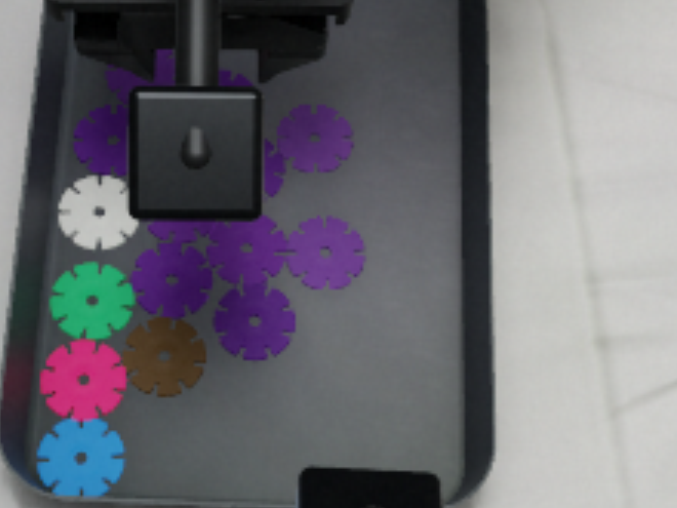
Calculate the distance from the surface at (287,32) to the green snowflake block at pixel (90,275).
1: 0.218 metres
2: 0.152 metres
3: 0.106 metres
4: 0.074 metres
2

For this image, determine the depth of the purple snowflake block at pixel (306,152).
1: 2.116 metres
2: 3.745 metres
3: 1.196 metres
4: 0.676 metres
4

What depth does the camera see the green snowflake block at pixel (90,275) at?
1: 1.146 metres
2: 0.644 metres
2

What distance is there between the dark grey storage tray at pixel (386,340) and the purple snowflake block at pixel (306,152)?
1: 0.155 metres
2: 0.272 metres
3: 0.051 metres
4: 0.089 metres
4

